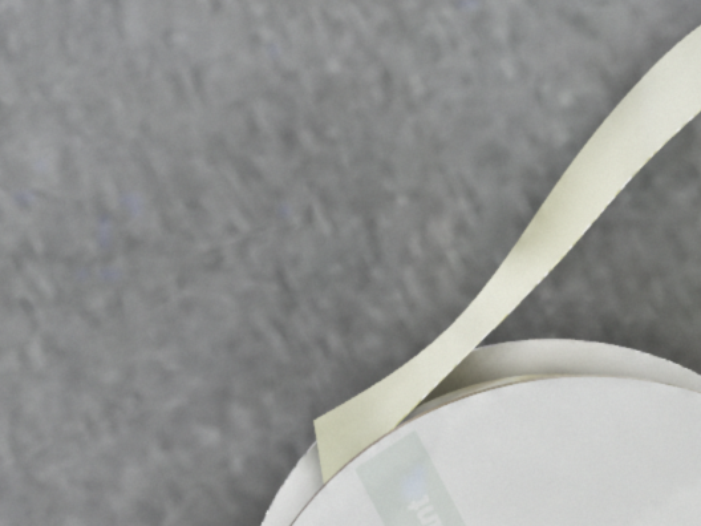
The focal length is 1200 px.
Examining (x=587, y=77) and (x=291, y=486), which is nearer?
(x=291, y=486)

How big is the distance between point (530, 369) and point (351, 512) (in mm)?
33

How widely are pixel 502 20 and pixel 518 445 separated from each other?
0.077 m

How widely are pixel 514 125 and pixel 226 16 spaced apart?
4.9 centimetres

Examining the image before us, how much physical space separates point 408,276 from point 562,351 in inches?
1.77

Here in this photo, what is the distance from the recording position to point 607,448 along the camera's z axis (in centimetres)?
13.8

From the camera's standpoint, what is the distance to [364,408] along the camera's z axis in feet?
0.495

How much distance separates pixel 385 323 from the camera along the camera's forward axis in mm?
197

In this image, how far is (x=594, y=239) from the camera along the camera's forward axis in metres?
0.194

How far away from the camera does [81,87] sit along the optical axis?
188mm

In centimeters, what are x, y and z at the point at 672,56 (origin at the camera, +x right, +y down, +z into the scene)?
(3.9, -2.5, 14.8)

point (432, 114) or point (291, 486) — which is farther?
point (432, 114)

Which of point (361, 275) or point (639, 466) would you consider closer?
point (639, 466)

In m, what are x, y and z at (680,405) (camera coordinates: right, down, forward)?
(0.037, 0.016, 0.137)

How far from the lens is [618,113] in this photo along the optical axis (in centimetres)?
14.9

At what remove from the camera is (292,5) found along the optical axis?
186mm

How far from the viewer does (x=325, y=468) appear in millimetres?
146

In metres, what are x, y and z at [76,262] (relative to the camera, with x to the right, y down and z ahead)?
(-0.045, 0.000, 0.193)

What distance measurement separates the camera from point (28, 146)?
0.621 feet

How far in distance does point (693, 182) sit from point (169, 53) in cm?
8.6

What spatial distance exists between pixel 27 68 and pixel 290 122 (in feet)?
0.140
